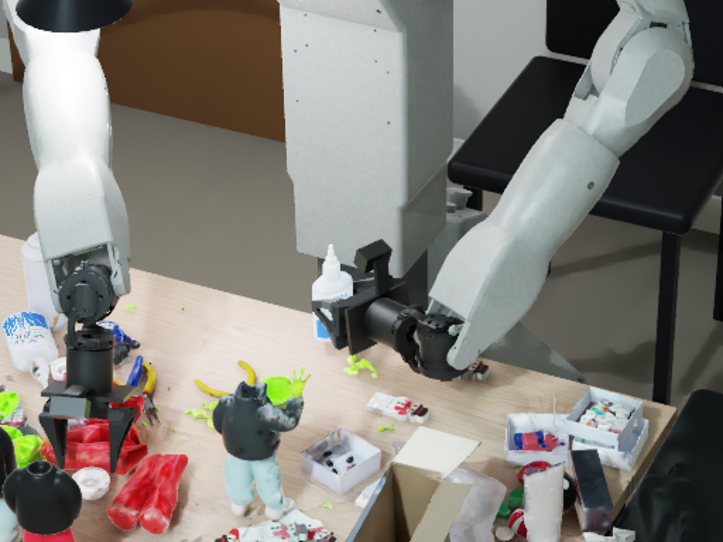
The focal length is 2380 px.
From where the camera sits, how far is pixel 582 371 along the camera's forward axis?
433.4 centimetres

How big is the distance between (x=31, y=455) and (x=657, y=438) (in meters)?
0.783

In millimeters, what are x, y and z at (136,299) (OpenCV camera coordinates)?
(-308, 40, 3261)

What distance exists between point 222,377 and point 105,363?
0.294m

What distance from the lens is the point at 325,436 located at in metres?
2.962

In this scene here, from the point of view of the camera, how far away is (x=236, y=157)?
4.972 m

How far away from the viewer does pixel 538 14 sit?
462.2 cm

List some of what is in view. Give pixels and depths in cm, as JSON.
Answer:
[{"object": "white cream tube", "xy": [538, 500], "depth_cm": 275.7}, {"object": "dark glossy box", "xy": [582, 462], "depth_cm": 289.1}, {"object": "cardboard box", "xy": [424, 500], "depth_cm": 270.2}, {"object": "white glue bottle", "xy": [333, 278], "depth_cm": 309.7}]

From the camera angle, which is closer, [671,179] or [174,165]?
[671,179]

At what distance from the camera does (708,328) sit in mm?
4438

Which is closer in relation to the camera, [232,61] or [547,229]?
[547,229]

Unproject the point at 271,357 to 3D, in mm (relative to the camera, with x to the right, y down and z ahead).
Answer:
(-118, 115, 3144)

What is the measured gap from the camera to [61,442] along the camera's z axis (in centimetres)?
289.7

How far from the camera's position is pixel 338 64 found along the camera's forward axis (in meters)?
3.120

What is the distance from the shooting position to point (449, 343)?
2.939 m

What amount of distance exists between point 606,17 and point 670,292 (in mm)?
544

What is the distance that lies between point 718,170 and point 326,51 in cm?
112.1

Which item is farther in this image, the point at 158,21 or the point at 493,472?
the point at 158,21
